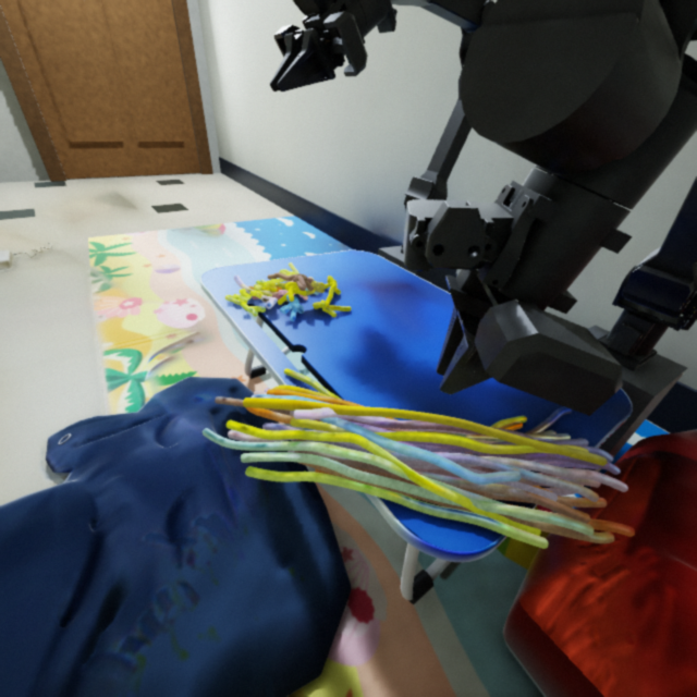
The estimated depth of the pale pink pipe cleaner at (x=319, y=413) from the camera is 294 mm.
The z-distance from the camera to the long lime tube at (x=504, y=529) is 272 mm.
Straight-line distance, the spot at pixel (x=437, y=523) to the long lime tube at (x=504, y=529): 51 mm.
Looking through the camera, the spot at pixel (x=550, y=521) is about 270 mm away.
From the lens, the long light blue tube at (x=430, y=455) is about 290 mm away.
